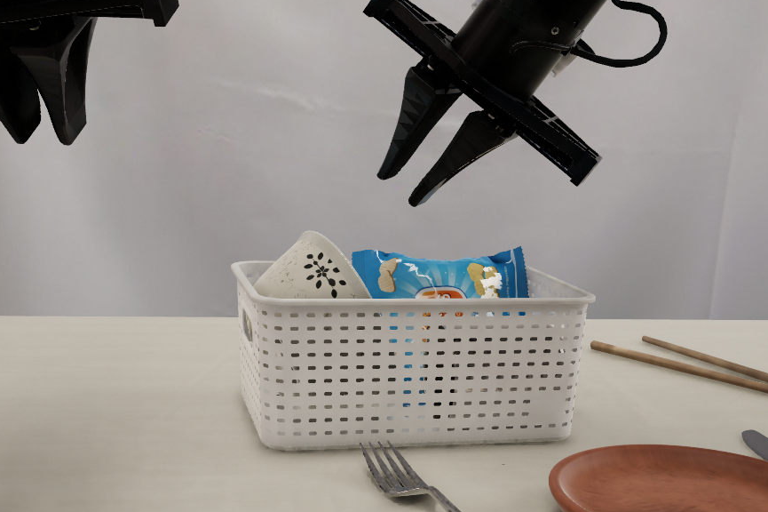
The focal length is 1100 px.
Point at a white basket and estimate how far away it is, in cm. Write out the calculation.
Position in the image: (285, 434)
Edge pixels: (240, 355), (579, 360)
Size in the image = √((579 − 240)² + (360 − 355)²) = 339 px
Real size ≈ 21.1 cm
Distance = focal length × real size / size in the image = 1100 × 21.1 / 339 = 68.5 cm
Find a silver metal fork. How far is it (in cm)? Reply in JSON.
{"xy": [442, 499], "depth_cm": 54.5}
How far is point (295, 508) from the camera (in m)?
0.56
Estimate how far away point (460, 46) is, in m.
0.63
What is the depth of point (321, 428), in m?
0.65
